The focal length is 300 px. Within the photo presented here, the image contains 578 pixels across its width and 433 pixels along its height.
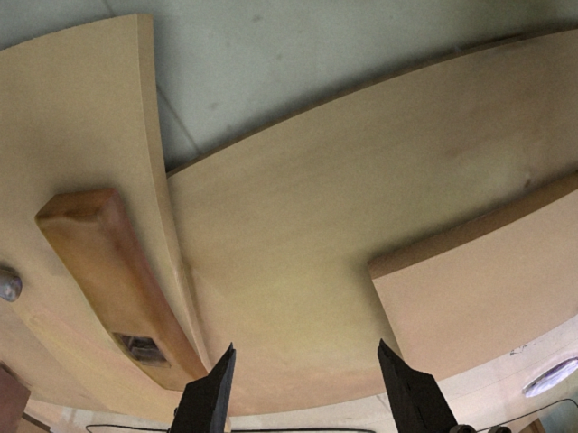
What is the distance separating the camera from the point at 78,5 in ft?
0.373

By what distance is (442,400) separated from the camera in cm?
7.9

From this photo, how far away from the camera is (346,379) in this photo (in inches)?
13.00

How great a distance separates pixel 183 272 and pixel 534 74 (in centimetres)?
27.6

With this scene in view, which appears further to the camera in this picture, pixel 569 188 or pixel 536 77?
pixel 569 188

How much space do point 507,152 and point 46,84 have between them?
27.7cm

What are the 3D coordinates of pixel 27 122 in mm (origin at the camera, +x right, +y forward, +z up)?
(-154, 123, 55)

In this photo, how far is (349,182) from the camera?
0.173m

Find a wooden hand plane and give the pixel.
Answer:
[108,272]

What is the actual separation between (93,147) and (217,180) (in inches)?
2.95

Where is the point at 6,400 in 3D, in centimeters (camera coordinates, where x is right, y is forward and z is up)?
(-69.4, 40.1, -45.4)

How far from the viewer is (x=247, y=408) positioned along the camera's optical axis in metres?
0.397

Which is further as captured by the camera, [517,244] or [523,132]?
[517,244]

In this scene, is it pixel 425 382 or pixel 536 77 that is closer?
pixel 425 382

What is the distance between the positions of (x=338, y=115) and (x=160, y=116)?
10.2 cm

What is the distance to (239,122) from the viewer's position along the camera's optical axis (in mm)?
163

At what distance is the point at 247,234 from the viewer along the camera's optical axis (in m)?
0.195

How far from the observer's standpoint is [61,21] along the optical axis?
11.7 centimetres
